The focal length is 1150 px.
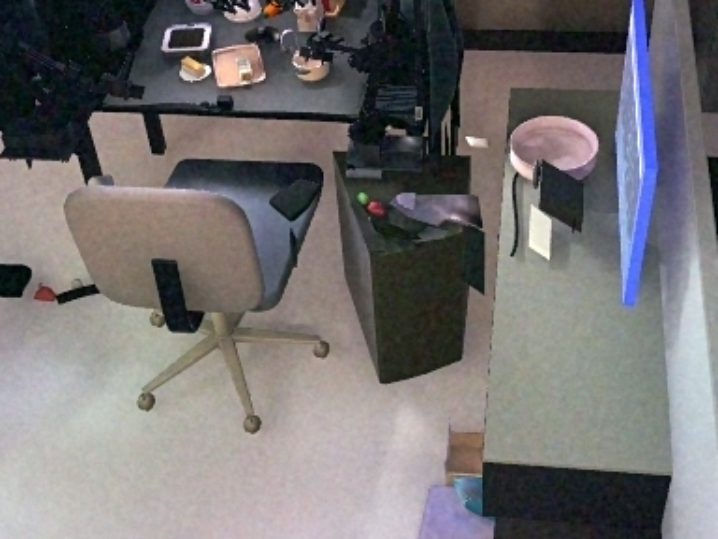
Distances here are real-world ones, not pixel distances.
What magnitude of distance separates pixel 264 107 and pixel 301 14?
1.344 feet

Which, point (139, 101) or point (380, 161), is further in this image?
point (139, 101)

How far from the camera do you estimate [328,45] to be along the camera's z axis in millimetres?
3185

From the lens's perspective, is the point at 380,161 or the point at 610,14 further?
the point at 610,14

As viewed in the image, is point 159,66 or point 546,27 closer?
point 159,66

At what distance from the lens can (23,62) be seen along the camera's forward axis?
3.522m

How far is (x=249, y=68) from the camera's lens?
3.612 metres

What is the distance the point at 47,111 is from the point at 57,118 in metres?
0.035

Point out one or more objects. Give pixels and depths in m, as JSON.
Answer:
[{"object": "rectangular tray", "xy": [223, 64], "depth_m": 3.704}]

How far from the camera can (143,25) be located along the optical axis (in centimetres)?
391.0

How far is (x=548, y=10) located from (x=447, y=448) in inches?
89.55

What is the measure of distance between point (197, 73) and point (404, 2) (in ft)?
2.554

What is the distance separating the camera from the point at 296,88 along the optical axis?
3586 millimetres

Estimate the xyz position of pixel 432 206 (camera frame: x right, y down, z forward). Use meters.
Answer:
(0.219, -0.186, 3.403)

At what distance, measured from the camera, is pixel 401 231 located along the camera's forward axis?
10.916ft

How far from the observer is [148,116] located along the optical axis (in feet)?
14.750

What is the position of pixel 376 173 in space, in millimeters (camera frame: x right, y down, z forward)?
(55, -298, 3550)

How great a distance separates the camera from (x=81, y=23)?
12.501 ft
